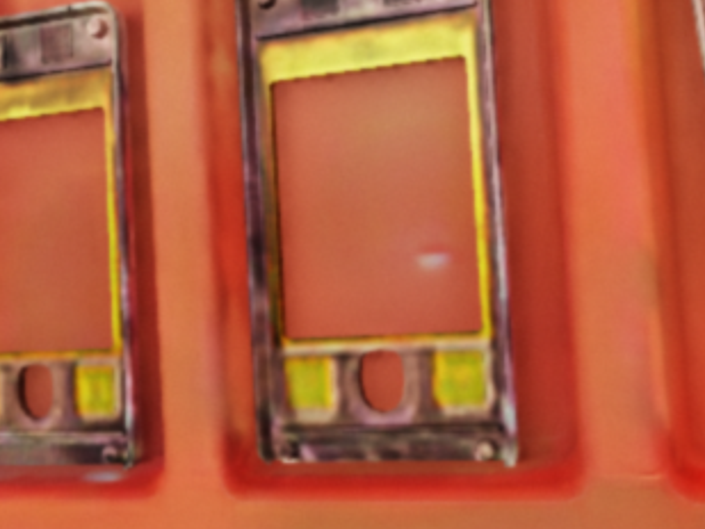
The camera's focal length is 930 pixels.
Query: Between the spot at (592, 158) and the spot at (295, 71), which is at greater depth?
Result: The spot at (295, 71) is further.
Query: closer to camera: the spot at (669, 441) or the spot at (432, 67)?
Result: the spot at (669, 441)
Query: Measure how far the spot at (482, 445) and the spot at (592, 158) are from each other. Report lengths in millimetres.
Result: The distance is about 52 millimetres.
Query: Now find how far the spot at (65, 142) is from the spot at (295, 71). Report lengths in millimetres.
Result: 54 millimetres or so.
Query: Tell me the distance from the viewpoint to the spot at (423, 272). Report lengths in millimetres.
Result: Its depth is about 168 millimetres.
Query: Say which is nearer to the lens: the spot at (482, 445) or the spot at (65, 142).
Result: The spot at (482, 445) is closest.
